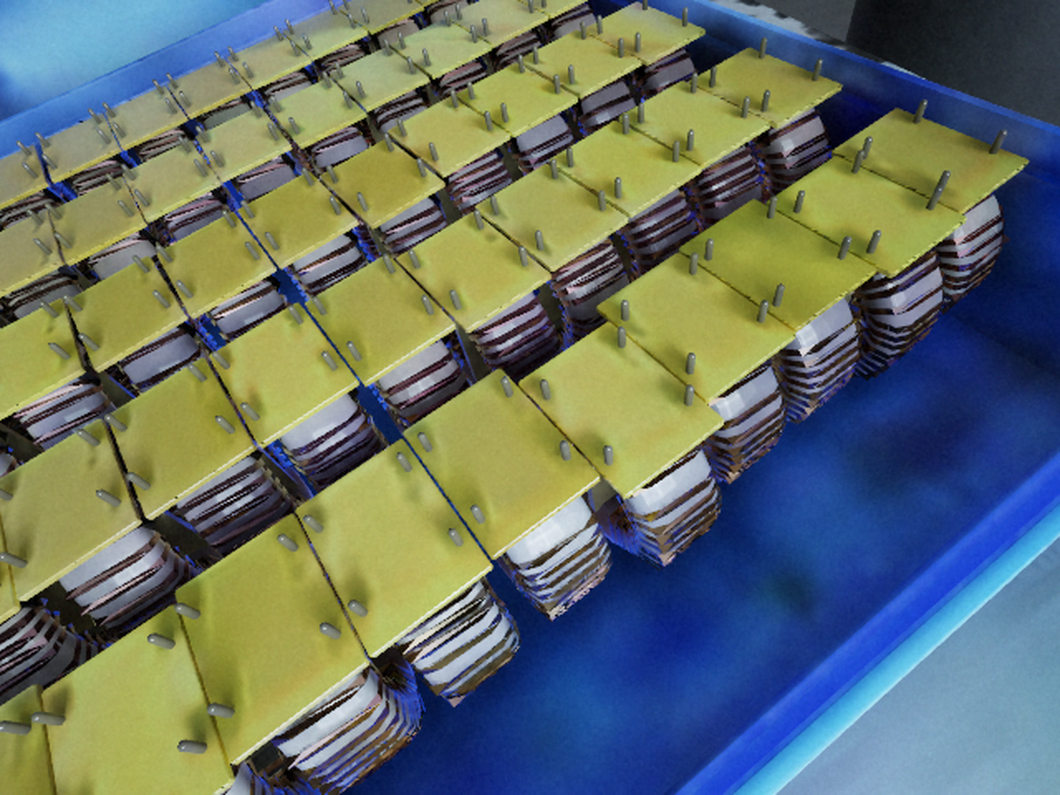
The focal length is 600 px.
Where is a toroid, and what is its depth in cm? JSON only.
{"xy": [259, 688], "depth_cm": 7.1}
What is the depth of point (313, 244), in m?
0.118
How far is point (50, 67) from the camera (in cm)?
17.6
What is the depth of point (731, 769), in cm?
6.1
